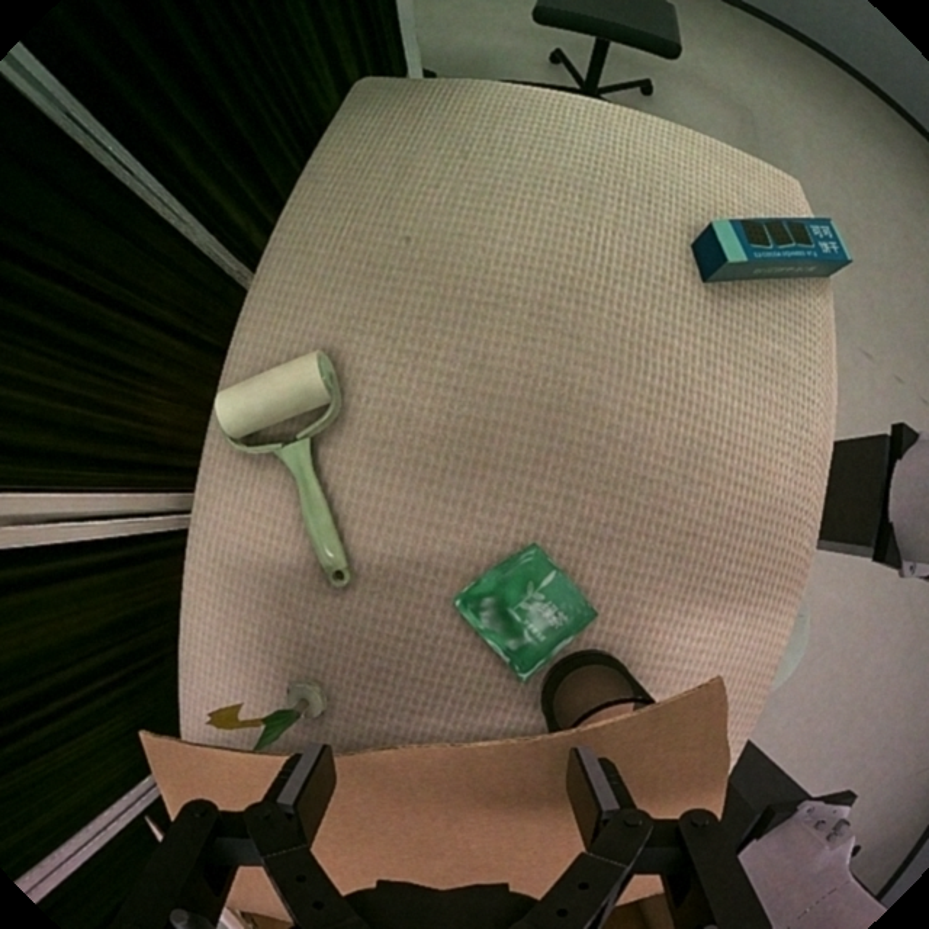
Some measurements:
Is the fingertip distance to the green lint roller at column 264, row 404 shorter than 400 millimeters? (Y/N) Y
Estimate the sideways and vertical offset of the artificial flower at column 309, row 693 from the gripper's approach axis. Left: 133 millimeters / down: 93 millimeters
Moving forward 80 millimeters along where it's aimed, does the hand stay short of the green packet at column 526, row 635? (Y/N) Y
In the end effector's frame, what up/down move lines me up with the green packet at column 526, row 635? Down: 27 millimeters
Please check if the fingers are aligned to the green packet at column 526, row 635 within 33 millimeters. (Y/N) N
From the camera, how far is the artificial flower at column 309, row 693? About 323 millimeters
